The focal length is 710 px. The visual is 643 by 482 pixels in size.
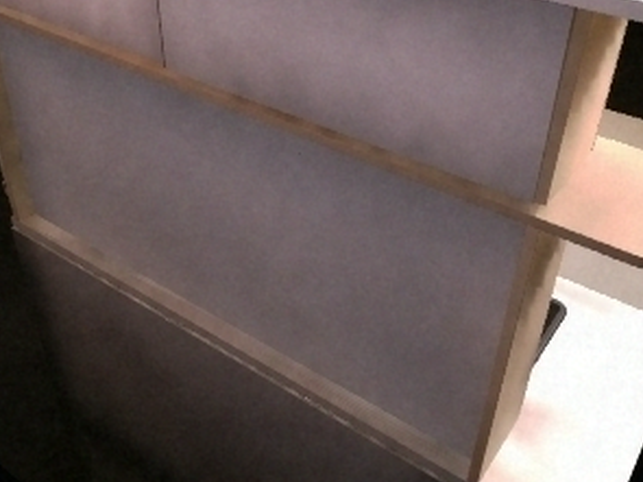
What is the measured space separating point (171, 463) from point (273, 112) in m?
0.556

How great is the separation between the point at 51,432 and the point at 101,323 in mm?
564

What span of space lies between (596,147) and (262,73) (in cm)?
24.2

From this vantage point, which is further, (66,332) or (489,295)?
(66,332)

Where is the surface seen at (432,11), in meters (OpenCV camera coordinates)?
(0.065, -0.133, 0.402)

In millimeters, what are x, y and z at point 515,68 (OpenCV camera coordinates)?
(109, -97, 388)

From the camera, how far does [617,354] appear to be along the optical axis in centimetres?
69.2

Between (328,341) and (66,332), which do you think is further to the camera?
(66,332)

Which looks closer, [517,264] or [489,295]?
[517,264]

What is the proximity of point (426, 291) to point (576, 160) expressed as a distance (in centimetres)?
15.0

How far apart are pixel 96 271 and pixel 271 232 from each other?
275mm

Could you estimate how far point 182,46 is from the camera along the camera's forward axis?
1.801 ft

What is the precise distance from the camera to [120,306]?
0.791 meters

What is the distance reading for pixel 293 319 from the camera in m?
0.653

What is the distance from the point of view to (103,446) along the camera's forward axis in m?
1.020

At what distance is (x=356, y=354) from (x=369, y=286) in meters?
0.081

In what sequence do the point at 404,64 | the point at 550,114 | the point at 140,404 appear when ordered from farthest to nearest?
the point at 140,404, the point at 404,64, the point at 550,114

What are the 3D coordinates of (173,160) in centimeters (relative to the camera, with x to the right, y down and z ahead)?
(-13.3, -7.4, 64.8)

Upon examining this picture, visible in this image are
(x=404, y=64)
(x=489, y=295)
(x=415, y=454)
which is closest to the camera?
(x=404, y=64)

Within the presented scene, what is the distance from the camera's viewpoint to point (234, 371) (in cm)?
71.2

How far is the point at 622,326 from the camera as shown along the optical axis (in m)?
0.724

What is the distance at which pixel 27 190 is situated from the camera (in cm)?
84.6

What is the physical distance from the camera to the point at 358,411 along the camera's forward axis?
63.7 cm
